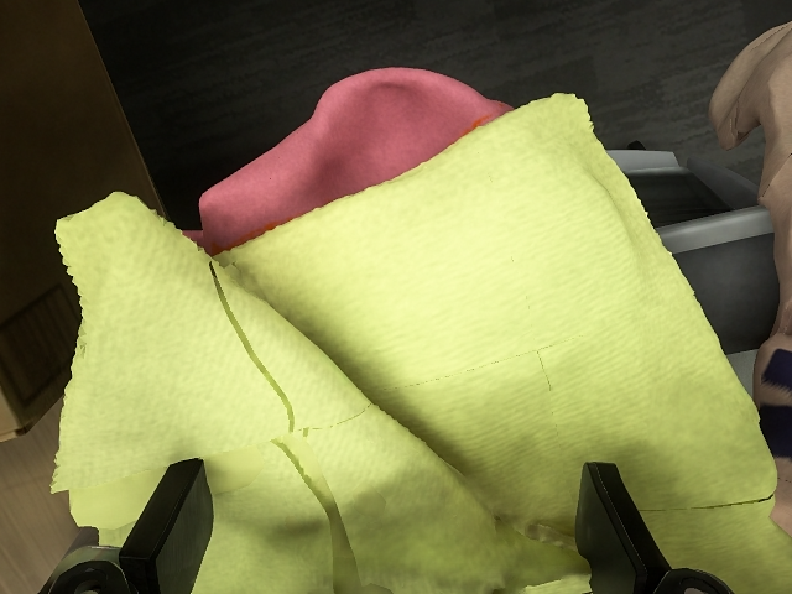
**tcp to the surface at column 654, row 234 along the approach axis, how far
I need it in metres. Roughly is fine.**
0.02m more.

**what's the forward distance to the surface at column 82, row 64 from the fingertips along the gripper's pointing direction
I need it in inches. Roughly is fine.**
Around 13in forward.

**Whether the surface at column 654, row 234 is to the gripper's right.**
yes

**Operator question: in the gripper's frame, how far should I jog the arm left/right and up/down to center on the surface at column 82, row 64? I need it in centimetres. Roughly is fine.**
Go 21cm to the left and 9cm up.

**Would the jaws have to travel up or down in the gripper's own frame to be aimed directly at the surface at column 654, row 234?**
Move the gripper up.

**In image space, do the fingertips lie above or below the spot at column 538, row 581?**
In the picture, the fingertips are above the spot at column 538, row 581.

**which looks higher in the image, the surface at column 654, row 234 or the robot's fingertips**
In the image, the surface at column 654, row 234 appears higher than the robot's fingertips.

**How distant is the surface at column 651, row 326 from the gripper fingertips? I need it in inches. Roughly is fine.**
3in in a straight line.

